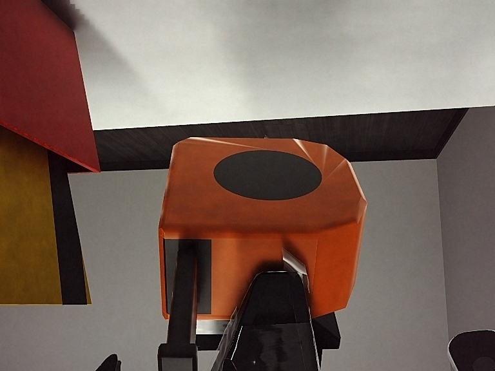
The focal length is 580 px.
side shift to align with point [488, 34] ... right 14 centimeters
side shift to align with point [12, 157] ... left 7 centimeters
the tape measure at [247, 227] position wrt fingertips ... right 1 centimeter, up 2 centimeters and forward 2 centimeters
fingertips to point [488, 34] along approach axis ... 21 centimeters
